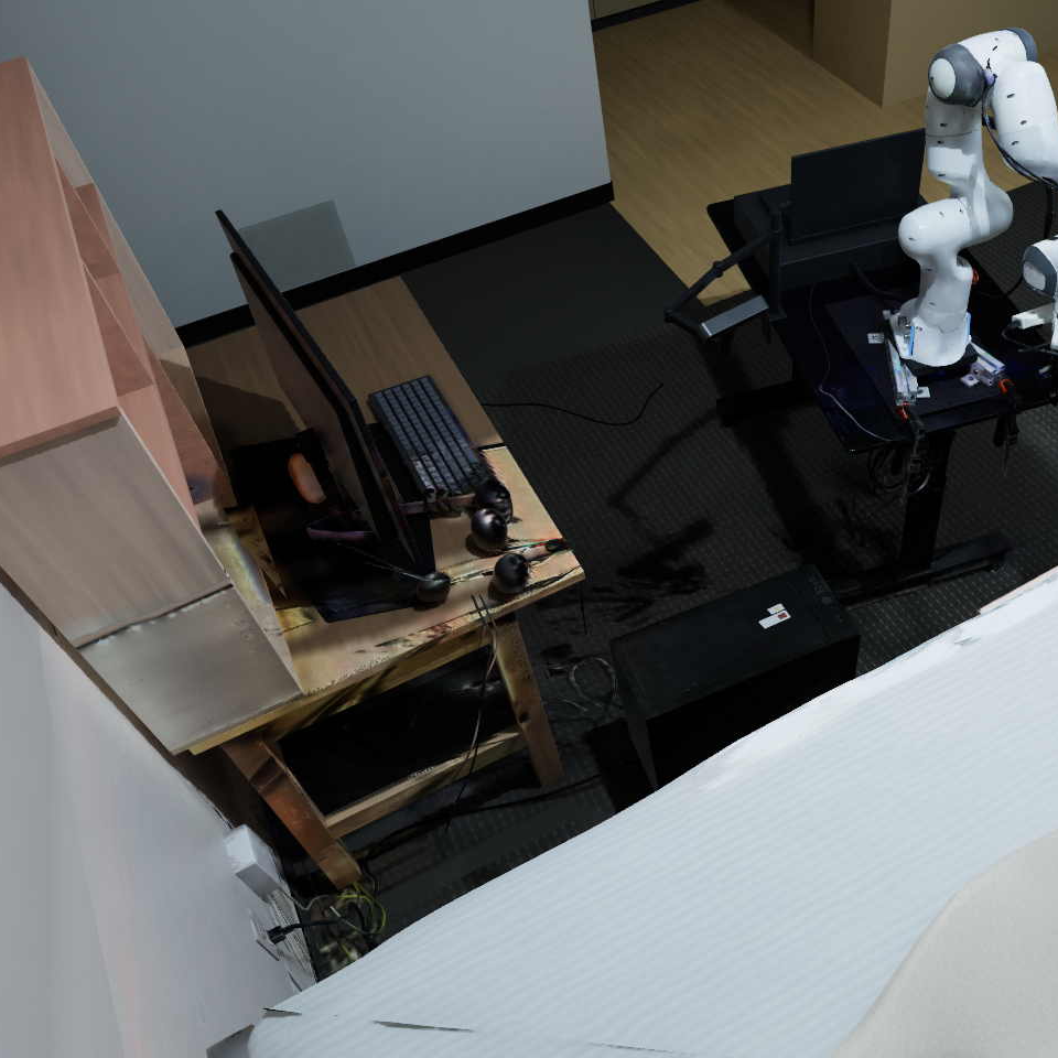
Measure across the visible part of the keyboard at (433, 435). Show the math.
Actual span ≈ 16.7 cm
Edges: (400, 457), (458, 420)
Apparent span = √((458 − 400)² + (457 − 420)²) = 69 px
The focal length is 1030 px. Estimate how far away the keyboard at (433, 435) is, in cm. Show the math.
Depth = focal length × actual span / apparent span = 1030 × 16.7 / 69 = 249.3 cm
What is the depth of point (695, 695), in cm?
226.9
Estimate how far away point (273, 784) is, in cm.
211.0
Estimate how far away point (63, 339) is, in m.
1.484
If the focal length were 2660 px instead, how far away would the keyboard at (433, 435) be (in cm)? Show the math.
Depth = focal length × actual span / apparent span = 2660 × 16.7 / 69 = 643.8 cm
